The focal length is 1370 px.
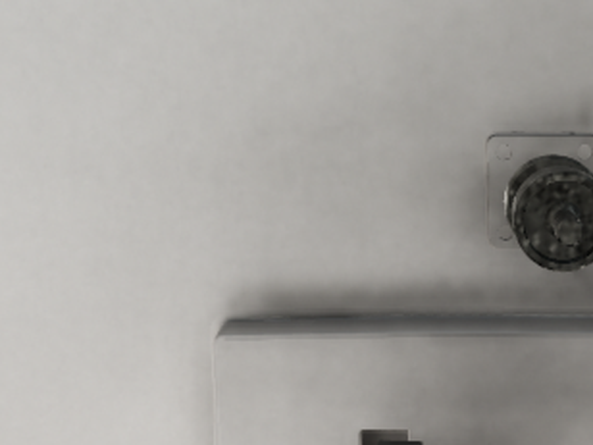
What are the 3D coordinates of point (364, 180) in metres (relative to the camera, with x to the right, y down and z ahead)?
(0.010, -0.006, 0.209)

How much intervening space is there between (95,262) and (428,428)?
5.7cm

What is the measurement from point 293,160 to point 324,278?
19 millimetres

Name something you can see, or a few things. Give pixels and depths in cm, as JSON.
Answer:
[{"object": "small dark connector", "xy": [538, 193], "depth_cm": 18.2}]

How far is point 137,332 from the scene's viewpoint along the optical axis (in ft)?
0.710

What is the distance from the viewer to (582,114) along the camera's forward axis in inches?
8.06

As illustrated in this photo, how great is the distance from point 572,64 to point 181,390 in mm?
79

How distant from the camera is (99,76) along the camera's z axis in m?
0.210

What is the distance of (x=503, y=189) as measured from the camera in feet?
0.676

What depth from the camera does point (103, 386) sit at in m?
0.218

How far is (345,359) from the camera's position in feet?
0.674

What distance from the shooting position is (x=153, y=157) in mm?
211

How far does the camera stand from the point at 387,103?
207mm

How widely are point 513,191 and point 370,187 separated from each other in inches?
1.02

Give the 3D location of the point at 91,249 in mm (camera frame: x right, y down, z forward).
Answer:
(-31, 4, 215)
